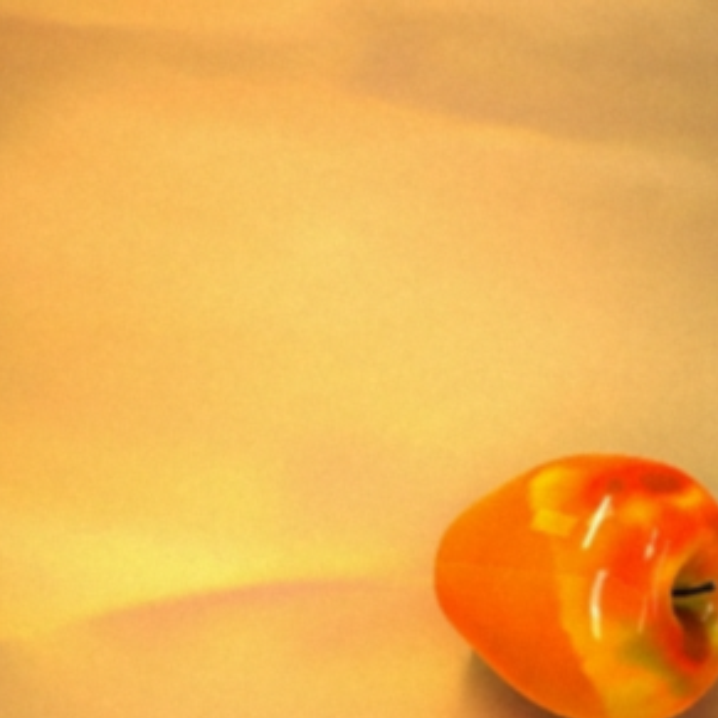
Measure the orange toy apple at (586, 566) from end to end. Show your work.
True size ≈ 8.2 cm
Edges: (503, 483), (707, 688)
Apparent size = √((707 − 503)² + (688 − 483)²) = 289 px
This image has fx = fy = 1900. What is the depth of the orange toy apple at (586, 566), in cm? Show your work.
Distance = focal length × true size / apparent size = 1900 × 8.2 / 289 = 53.9 cm
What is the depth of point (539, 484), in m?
0.543
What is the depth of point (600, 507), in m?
0.526
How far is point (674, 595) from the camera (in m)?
0.540
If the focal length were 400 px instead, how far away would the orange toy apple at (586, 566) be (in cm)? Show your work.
Distance = focal length × true size / apparent size = 400 × 8.2 / 289 = 11.3 cm
